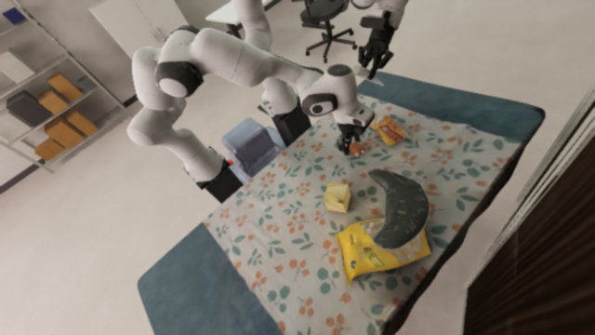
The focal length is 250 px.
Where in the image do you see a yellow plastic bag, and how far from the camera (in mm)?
(362, 263), 680 mm

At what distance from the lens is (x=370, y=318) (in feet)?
2.068

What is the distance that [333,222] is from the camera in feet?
2.699

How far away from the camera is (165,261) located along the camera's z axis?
3.086 ft

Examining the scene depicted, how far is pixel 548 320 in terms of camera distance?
0.416m

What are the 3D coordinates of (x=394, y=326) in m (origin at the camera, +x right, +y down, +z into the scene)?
(0.254, 0.415, 0.650)

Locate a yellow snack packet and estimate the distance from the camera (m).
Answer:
(388, 125), 0.987 m

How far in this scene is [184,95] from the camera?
0.662m

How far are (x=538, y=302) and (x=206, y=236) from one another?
932 millimetres

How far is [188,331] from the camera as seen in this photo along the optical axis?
75.2cm

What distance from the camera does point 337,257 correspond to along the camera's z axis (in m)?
0.750

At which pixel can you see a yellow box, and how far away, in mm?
(341, 196), 795 mm

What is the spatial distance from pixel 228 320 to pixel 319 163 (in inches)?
24.16

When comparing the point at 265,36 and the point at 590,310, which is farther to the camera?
the point at 265,36

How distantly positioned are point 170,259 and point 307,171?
2.021 feet

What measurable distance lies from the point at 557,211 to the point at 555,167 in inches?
3.54

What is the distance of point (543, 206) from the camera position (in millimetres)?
518

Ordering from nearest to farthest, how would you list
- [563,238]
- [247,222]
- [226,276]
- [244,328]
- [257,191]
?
[563,238], [244,328], [226,276], [247,222], [257,191]

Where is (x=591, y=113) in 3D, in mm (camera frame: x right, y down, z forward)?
(474, -88, 400)

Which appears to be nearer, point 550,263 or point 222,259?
point 550,263
